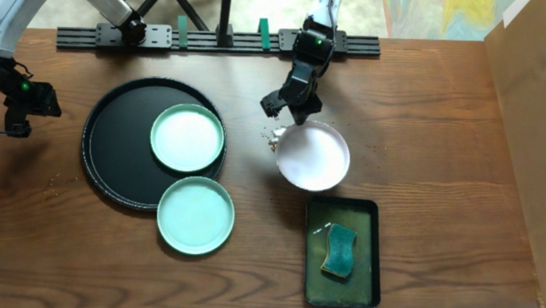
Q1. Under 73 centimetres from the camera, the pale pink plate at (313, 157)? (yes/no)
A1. No

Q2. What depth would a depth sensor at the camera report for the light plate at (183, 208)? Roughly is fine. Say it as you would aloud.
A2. One hundred twenty-two centimetres

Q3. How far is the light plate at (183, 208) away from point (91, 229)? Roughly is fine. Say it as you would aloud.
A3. Twenty-two centimetres

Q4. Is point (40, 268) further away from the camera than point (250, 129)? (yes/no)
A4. No

